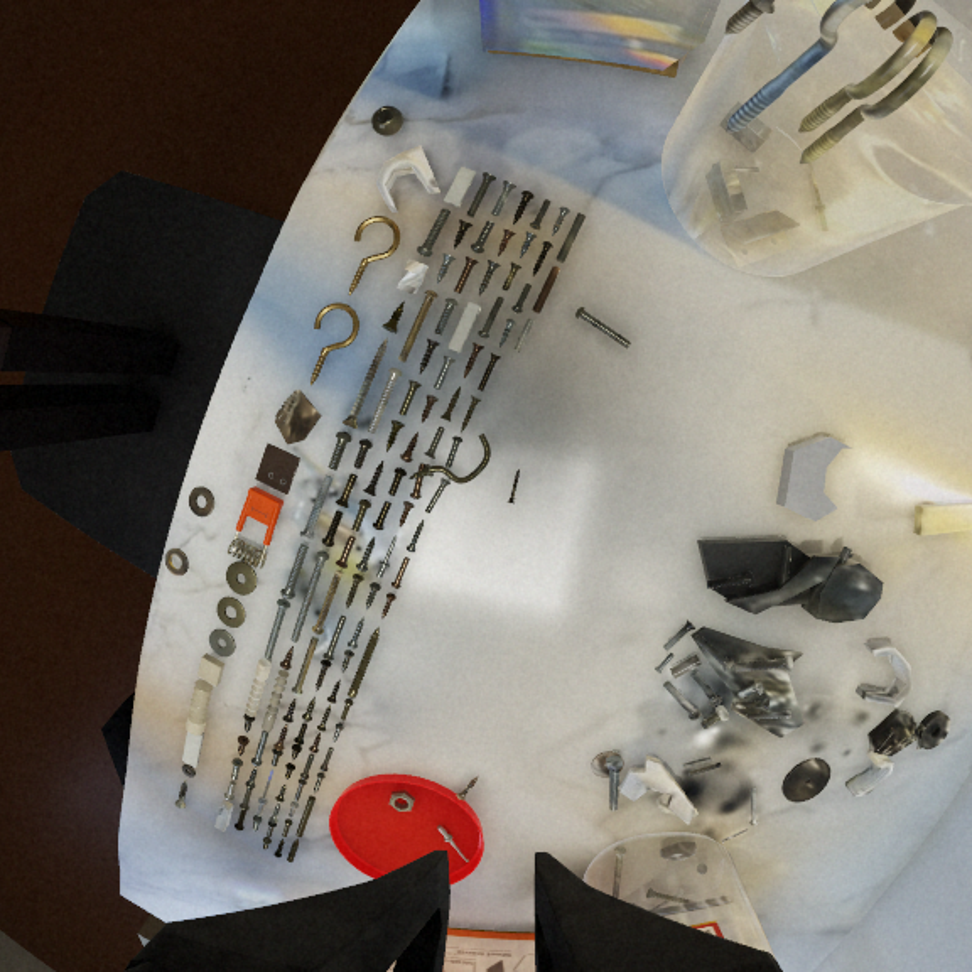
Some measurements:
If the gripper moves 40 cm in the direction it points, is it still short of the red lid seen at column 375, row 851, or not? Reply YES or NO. NO
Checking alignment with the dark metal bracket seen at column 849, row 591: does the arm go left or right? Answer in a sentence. With the gripper as reference, the dark metal bracket seen at column 849, row 591 sits to the right.
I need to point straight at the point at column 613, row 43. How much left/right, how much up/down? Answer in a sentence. Aiming the tool tip at the point at column 613, row 43 without moving forward requires 5.5 cm to the right and 33.0 cm up.
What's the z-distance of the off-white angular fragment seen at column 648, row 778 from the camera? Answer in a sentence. The camera depth at the off-white angular fragment seen at column 648, row 778 is 32.1 cm.
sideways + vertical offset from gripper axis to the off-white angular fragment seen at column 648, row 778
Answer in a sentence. Aligning the claw with the off-white angular fragment seen at column 648, row 778 in the tool frame takes 8.5 cm to the right and 8.2 cm down.
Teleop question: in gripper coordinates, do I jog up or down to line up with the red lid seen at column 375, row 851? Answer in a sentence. For pointing at the red lid seen at column 375, row 851, the required vertical shift in the tool frame is down.
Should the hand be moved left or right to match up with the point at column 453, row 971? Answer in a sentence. Relative to my fingers, the point at column 453, row 971 is on my left.
